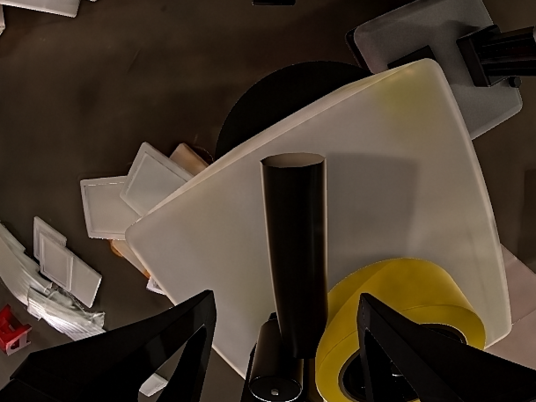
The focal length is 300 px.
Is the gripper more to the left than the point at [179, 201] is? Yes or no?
no
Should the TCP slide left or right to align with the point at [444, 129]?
right
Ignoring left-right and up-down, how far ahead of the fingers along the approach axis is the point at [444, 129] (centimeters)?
6.8
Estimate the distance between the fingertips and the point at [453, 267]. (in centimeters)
13.4
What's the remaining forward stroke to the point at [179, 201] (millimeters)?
71
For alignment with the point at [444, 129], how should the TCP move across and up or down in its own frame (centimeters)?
right 8.8 and up 6.3
